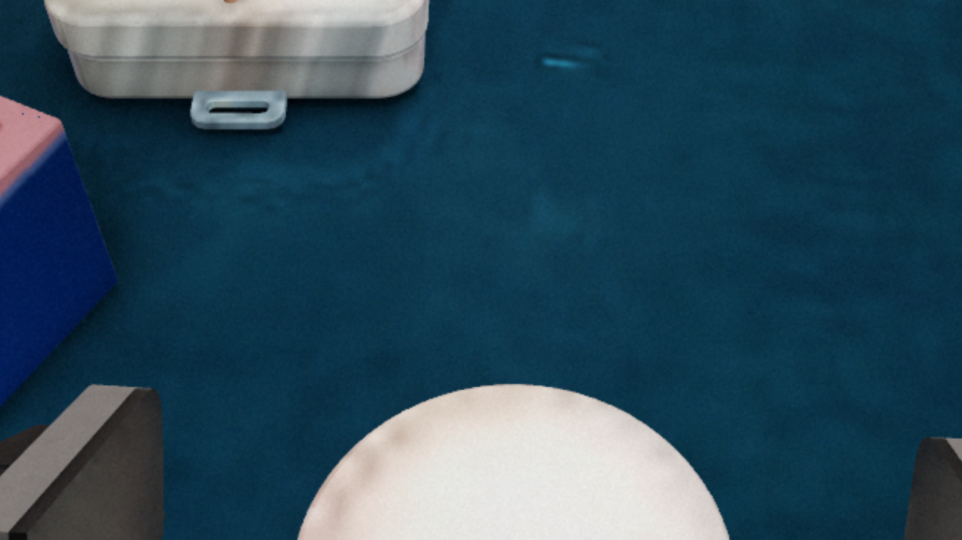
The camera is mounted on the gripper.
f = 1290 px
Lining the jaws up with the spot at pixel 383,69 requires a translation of 4 centimetres left and 2 centimetres up.
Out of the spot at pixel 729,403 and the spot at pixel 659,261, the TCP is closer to the spot at pixel 729,403.
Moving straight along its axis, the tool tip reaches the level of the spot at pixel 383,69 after 18 centimetres.
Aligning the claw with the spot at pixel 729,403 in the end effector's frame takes 4 centimetres right and 4 centimetres down.
